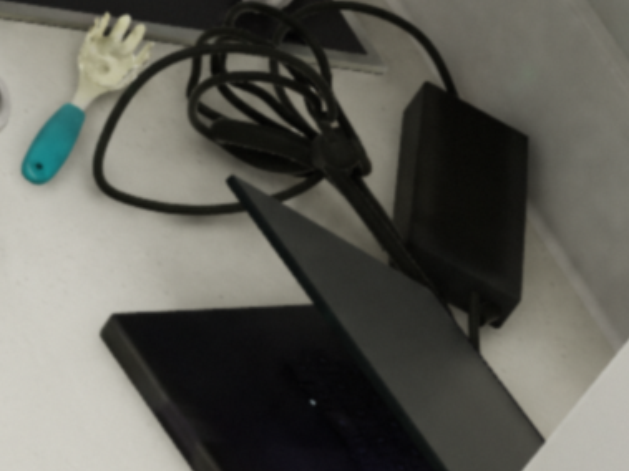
(1) Any idea how far the black power adapter at (x=457, y=241) is from the surface at (x=594, y=355)?
Solution: 11 cm
(2) Estimate the true distance between the surface at (x=438, y=163) and the surface at (x=126, y=218).
Solution: 23 cm
(3) What is the true 3D distance from the surface at (x=392, y=30) to the surface at (x=347, y=226)?
Solution: 23 cm
(4) How far does the camera sit from the surface at (x=594, y=355)?
Solution: 217 cm
